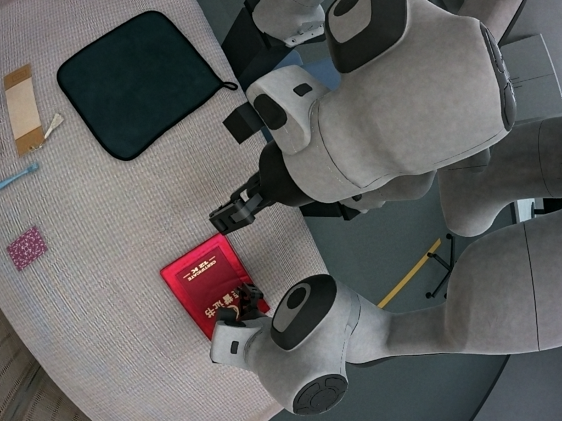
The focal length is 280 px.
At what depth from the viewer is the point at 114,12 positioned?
45.3 cm

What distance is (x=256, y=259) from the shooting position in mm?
619

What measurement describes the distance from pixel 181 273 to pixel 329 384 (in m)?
0.382

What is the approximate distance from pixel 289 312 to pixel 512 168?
13.99 inches

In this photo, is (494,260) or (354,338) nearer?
(494,260)

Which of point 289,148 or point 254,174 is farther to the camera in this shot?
point 254,174

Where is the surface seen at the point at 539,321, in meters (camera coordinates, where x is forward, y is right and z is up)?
(0.115, 0.171, -0.074)

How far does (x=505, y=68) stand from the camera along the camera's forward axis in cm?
11.9

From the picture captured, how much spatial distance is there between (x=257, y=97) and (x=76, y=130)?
471mm

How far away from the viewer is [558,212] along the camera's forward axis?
0.132 metres

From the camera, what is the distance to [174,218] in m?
0.539

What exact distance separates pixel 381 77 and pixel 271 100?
8.6 cm

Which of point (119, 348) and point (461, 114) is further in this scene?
point (119, 348)

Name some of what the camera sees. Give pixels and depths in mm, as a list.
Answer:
- pink patterned card [27,247]: 388 mm

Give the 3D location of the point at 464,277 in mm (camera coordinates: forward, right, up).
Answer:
(177, 142, -52)

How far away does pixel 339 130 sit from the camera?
0.178 metres

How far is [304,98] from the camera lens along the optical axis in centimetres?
20.8

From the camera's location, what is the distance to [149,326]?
505mm
